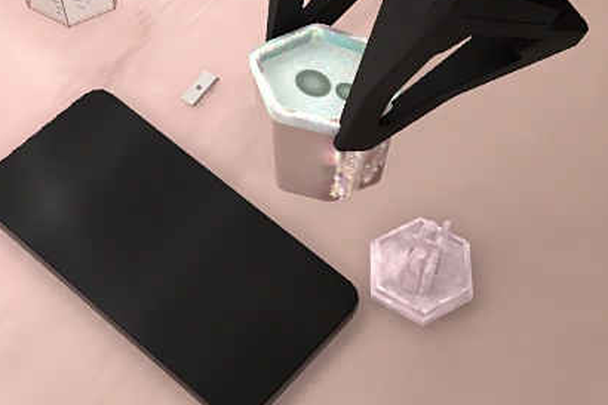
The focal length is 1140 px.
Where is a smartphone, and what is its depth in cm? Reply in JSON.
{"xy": [116, 168], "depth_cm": 45.6}
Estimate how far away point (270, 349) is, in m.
0.420
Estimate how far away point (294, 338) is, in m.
0.423
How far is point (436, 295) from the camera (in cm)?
43.9
